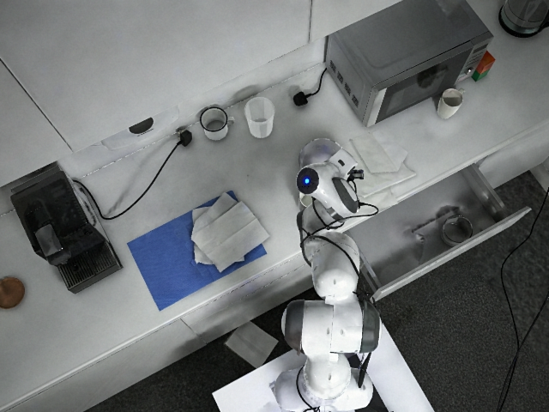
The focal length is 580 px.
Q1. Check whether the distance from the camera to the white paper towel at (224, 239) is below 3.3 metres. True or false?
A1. True

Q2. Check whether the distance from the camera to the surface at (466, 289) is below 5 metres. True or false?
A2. True

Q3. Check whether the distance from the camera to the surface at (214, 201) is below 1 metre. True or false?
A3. False

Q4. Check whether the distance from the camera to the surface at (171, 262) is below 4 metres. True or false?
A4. True

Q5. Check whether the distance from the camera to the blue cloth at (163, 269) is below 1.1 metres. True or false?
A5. False

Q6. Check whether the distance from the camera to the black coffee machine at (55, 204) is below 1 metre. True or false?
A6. False

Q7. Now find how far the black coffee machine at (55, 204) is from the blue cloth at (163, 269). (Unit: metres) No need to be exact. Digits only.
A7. 0.4

